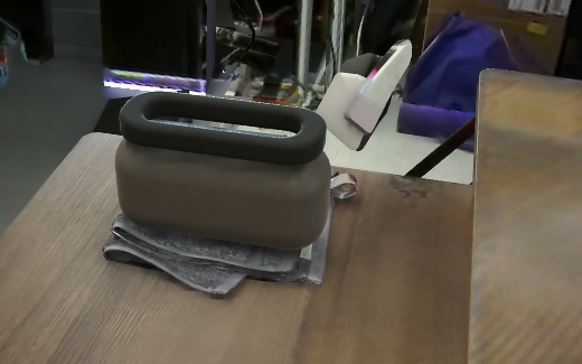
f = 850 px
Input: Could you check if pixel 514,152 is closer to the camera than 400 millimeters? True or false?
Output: false
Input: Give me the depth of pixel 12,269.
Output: It's about 715 millimeters away.
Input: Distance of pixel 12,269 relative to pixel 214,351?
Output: My estimate is 198 millimeters.
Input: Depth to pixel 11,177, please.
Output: 2128 millimeters from the camera.
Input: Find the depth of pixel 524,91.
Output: Close to 752 millimeters.
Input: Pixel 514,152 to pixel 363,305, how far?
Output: They're about 171 millimeters apart.
